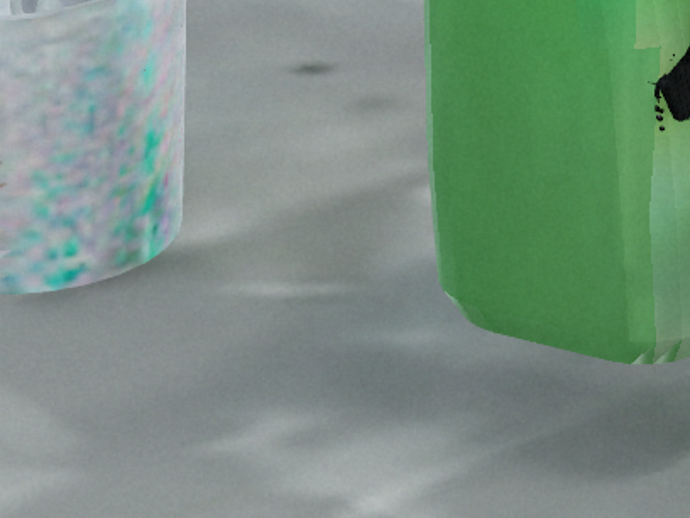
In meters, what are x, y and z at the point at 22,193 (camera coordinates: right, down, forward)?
(-0.100, -0.020, 1.828)

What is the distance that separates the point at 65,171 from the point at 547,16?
0.738ft

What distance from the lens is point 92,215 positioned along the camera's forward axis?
1839mm

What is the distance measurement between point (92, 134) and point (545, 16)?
21.6 centimetres

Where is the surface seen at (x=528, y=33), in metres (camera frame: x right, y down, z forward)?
(0.052, -0.064, 1.666)

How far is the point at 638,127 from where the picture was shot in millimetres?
1661

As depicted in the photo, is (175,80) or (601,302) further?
(175,80)

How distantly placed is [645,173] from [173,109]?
0.236 m

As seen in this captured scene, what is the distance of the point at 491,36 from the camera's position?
167.4 centimetres

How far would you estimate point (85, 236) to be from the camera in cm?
184.1

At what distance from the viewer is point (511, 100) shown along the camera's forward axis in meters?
1.679

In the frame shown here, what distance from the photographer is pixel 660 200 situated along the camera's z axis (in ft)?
5.479

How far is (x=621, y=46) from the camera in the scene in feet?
5.420

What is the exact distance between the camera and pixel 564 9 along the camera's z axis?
1.655 meters

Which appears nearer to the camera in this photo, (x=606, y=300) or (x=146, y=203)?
(x=606, y=300)

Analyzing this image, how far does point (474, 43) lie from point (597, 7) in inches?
1.80

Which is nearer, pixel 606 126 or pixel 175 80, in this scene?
pixel 606 126

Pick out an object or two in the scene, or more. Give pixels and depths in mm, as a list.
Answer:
- green bottle (562,253): 1689 mm
- round brush holder (39,205): 1831 mm
